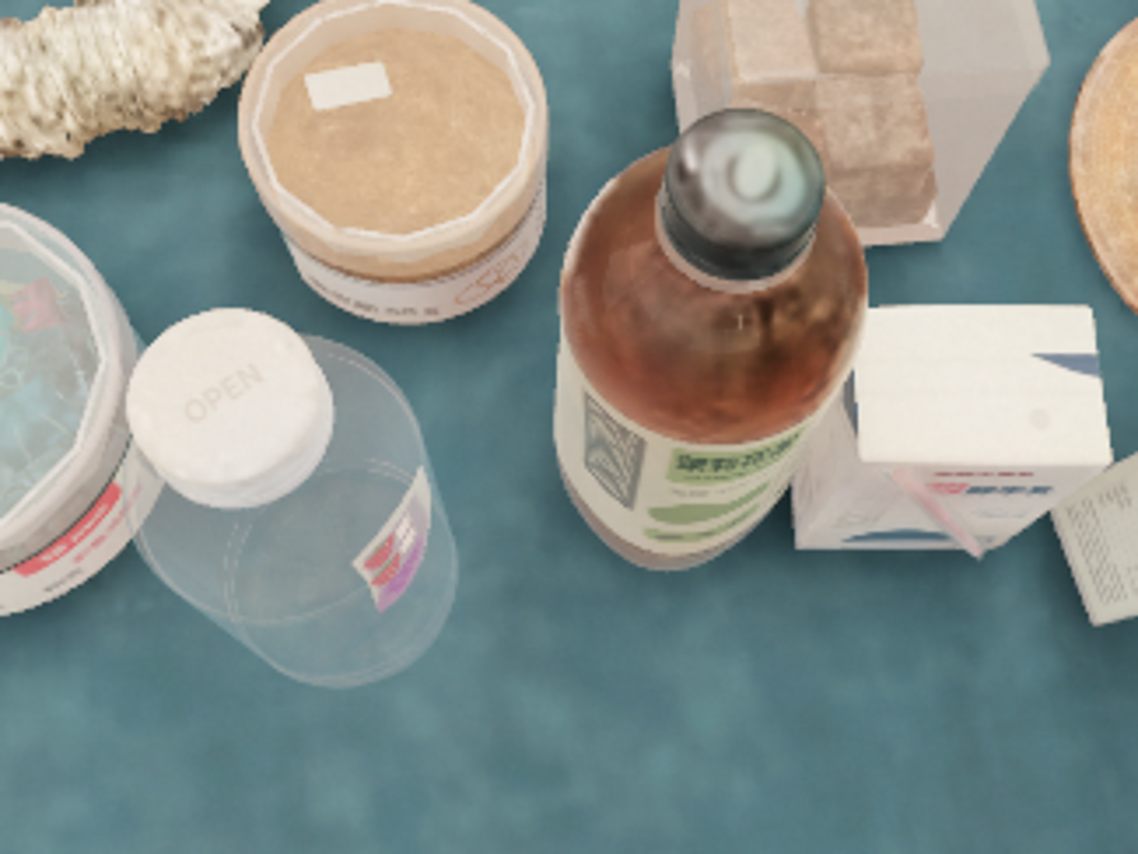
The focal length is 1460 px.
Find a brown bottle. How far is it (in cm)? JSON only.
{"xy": [663, 400], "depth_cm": 29.2}
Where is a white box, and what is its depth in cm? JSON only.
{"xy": [884, 449], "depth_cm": 34.4}
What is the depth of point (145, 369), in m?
0.256
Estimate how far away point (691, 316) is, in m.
0.281
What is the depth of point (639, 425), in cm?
30.5
